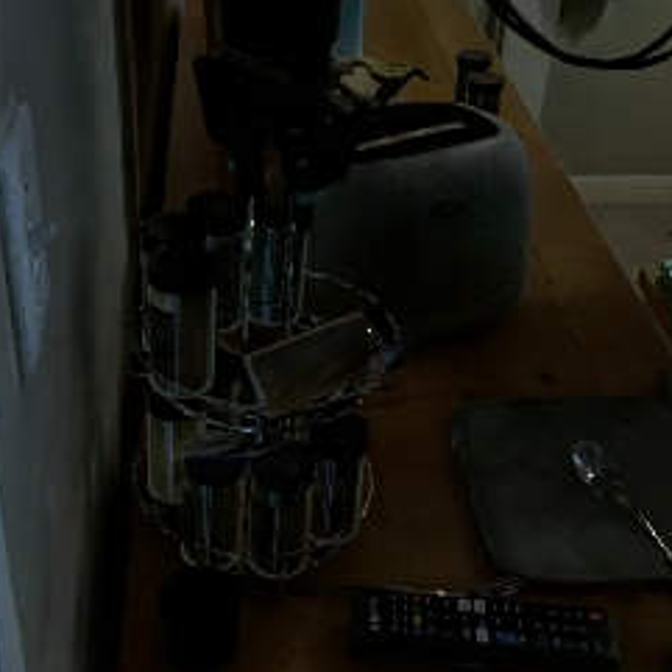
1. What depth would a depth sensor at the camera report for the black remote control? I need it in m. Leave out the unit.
0.678
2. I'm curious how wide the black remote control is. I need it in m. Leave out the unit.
0.044
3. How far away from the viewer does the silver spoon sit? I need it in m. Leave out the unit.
0.834
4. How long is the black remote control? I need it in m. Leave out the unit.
0.172
